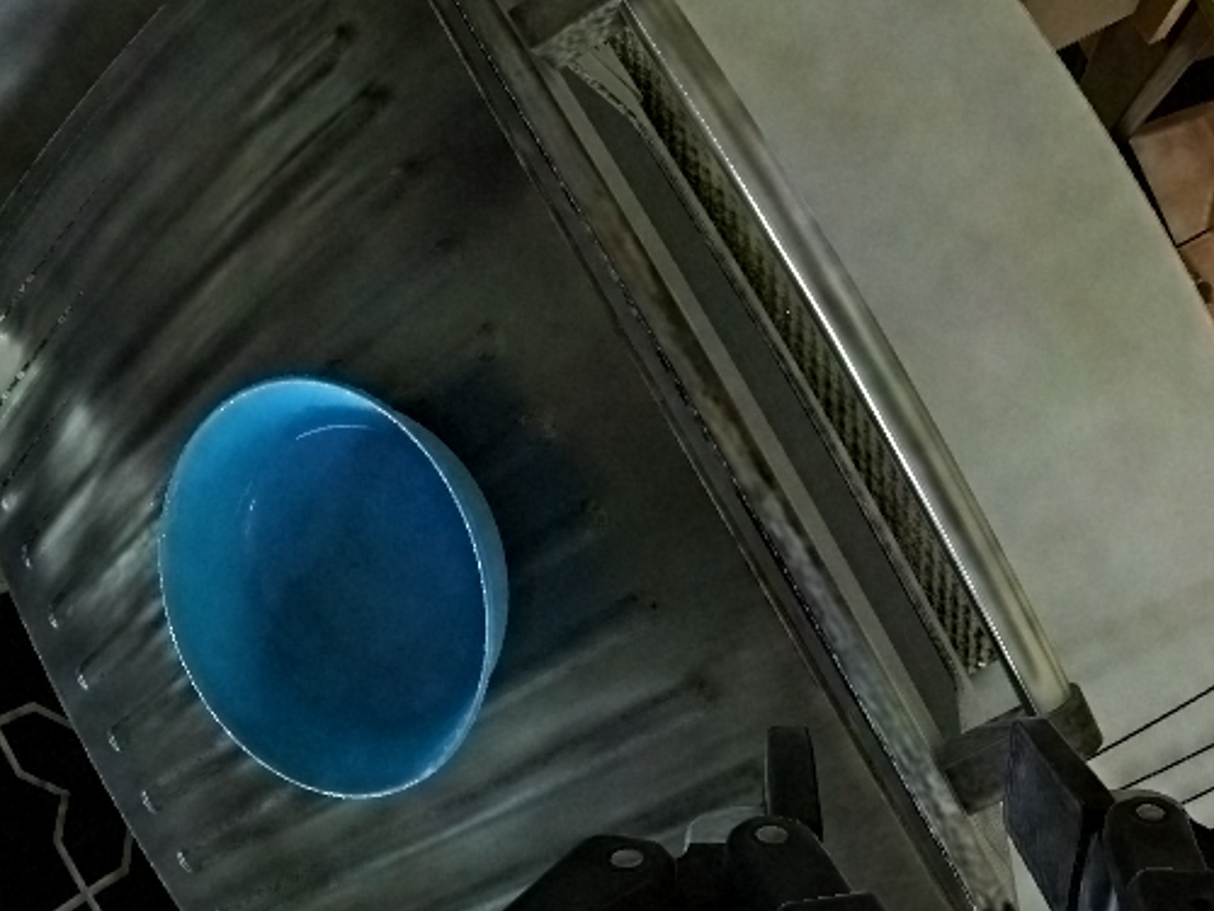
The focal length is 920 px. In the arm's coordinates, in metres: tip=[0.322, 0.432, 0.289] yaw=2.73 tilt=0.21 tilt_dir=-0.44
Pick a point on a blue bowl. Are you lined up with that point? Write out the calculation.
Blue bowl: at (287, 576)
Spot straight below the gripper: (923, 506)
Offset right in the picture ≈ -0.193 m
Offset up in the picture ≈ 0.010 m (as if seen from straight overhead; perspective puts the point's pixel below the landing spot)
Picture right, in the arm's axes = (cos(yaw), sin(yaw)) = (cos(2.73), sin(2.73)) = (-0.916, 0.400)
Picture up, in the arm's axes = (-sin(yaw), cos(yaw)) = (-0.400, -0.916)
Move = offset right × picture right + offset up × picture up = -0.193 × (-0.916, 0.400) + 0.010 × (-0.400, -0.916) = (0.173, -0.086) m
Goal = tip + move = (0.322, 0.432) + (0.173, -0.086) = (0.495, 0.346) m
Distance to move = √(0.173² + (-0.086)²) = 0.193 m
Lined up (within 0.02 m)? 0.193 ≥ 0.02, so no
